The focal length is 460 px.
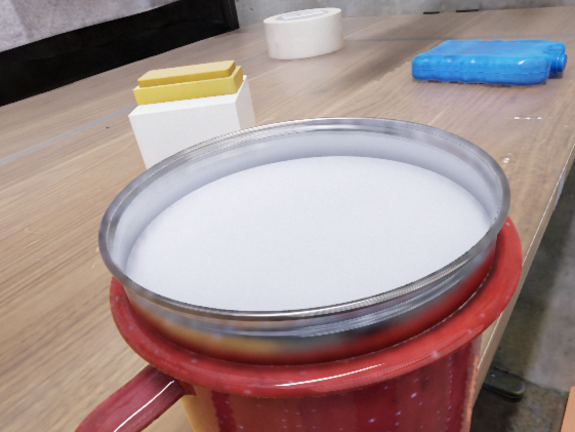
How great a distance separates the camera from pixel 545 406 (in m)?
1.062

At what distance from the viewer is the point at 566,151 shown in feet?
1.018

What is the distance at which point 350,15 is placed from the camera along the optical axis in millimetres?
1001

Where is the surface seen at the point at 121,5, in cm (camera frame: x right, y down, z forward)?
(-26.4, -33.2, 79.4)

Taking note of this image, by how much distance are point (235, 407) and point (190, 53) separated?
866mm

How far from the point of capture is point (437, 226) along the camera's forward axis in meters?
0.102

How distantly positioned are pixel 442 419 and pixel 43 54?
85.0 centimetres

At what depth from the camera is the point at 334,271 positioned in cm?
9.2

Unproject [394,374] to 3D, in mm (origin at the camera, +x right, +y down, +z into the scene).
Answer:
(17, 25, 70)

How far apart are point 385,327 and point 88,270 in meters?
0.234

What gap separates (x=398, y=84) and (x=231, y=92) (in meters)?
0.272

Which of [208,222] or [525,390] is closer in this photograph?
[208,222]

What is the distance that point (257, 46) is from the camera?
2.757 ft

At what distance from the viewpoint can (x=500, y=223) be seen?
7.9 cm

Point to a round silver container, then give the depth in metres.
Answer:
[290,202], 0.121 metres

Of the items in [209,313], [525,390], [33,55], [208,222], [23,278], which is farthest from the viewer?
[525,390]

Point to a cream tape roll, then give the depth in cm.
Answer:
[320, 28], 68.0 cm

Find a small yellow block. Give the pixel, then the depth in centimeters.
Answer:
(196, 77), 29.5 centimeters

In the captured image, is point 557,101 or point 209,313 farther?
point 557,101

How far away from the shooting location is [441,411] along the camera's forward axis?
9.1 centimetres
